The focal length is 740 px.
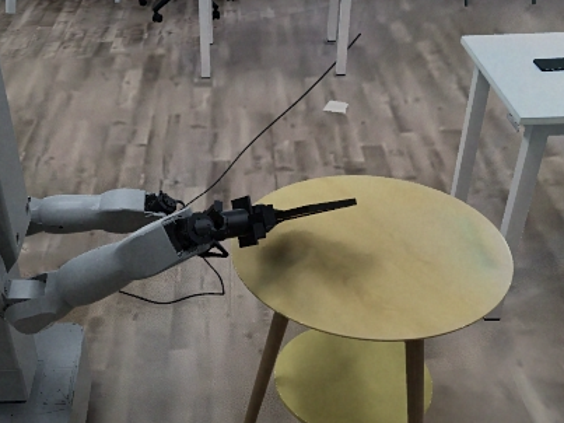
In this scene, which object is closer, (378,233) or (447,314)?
(447,314)

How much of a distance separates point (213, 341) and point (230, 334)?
6.6 centimetres

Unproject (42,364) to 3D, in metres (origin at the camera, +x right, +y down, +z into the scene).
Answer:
(-0.665, 0.427, 1.988)

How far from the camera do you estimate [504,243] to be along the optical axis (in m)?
1.736

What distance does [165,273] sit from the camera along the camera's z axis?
2748 millimetres

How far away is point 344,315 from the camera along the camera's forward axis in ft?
4.962

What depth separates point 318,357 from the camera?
78.69 inches

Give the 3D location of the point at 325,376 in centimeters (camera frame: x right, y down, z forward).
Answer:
(11.2, 42.9, 194.4)

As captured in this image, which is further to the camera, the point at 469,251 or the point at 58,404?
the point at 58,404

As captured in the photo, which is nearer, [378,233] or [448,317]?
[448,317]

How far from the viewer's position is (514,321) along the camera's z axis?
2.592 meters

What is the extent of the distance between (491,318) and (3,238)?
1.696 m

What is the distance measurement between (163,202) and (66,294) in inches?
19.49

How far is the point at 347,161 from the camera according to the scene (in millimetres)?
3472

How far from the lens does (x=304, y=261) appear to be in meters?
1.660

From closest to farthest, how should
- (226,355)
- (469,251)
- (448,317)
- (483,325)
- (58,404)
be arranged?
(448,317), (469,251), (58,404), (226,355), (483,325)

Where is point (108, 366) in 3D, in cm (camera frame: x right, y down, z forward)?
(-56.1, 50.2, 233.8)

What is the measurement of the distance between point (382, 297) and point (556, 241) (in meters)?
1.647

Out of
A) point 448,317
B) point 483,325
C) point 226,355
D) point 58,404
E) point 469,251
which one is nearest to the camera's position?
point 448,317

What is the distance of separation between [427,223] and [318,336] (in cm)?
48.1

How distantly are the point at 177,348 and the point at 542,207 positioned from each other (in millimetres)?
1653

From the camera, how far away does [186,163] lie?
11.287 ft

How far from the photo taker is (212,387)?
2.283 m
